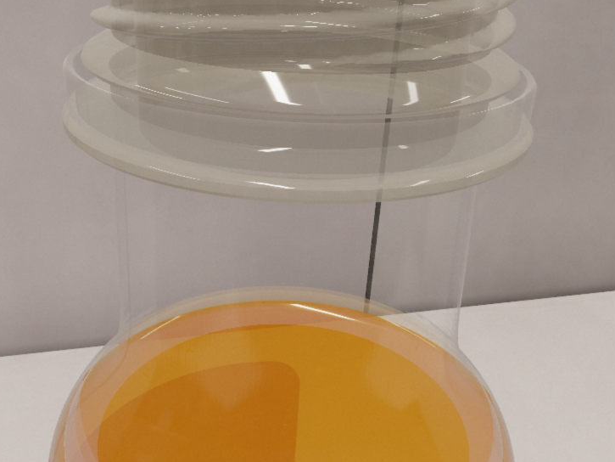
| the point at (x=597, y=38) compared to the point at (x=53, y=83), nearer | point at (x=53, y=83) |
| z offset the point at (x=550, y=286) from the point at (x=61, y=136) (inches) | 4.0 |
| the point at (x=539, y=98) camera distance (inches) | 13.0 |
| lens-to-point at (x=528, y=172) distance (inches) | 13.6 |
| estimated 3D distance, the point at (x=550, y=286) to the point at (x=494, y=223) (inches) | 2.2 |
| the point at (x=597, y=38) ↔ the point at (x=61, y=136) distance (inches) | 9.2 |
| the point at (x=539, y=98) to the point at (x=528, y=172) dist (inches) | 1.4 |
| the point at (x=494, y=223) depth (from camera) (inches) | 13.9 |
